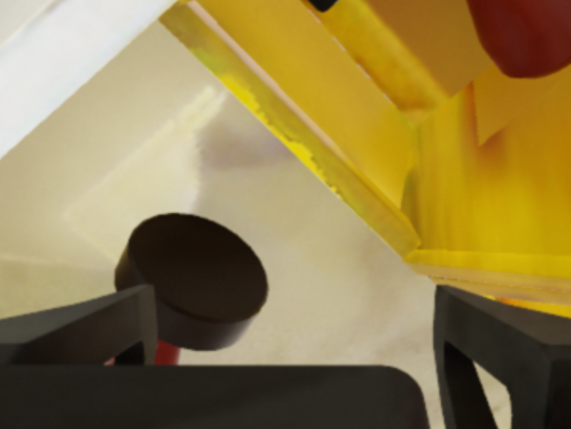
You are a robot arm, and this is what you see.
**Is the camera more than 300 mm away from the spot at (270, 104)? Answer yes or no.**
no

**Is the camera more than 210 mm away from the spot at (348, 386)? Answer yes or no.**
no

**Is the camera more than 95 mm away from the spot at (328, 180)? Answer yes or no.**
yes

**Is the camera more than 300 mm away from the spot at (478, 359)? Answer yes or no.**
no

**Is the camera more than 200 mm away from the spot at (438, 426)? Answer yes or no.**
yes

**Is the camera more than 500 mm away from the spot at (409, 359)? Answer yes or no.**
no

